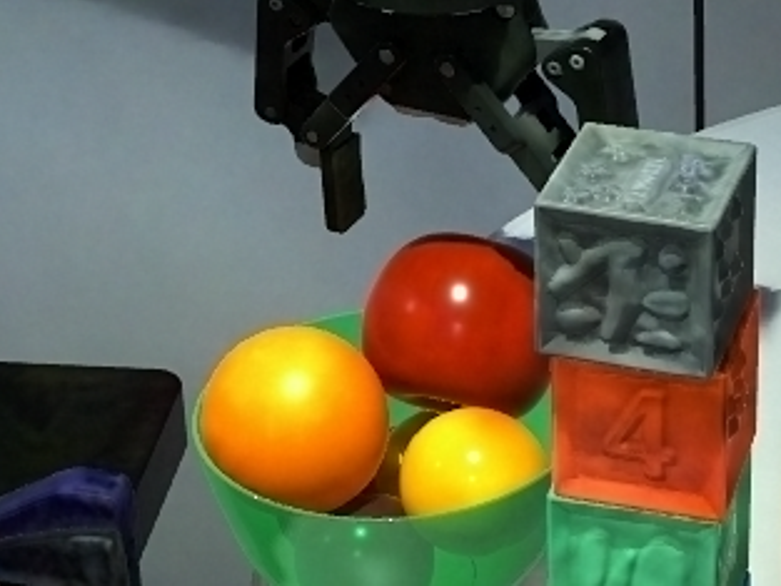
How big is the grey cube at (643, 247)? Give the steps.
True size: about 7.4 cm
Opposite edges: (628, 368), (658, 132)
Size in the image = sqrt((658 - 628)^2 + (368 - 132)^2) = 238 px
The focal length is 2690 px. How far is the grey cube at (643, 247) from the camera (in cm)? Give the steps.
Depth = focal length * true size / size in the image = 2690 * 7.4 / 238 = 83.6 cm
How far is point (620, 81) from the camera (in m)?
0.959
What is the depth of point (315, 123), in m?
1.023
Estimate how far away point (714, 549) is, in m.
0.822
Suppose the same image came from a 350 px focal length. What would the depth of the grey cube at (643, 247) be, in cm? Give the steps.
Depth = focal length * true size / size in the image = 350 * 7.4 / 238 = 10.9 cm
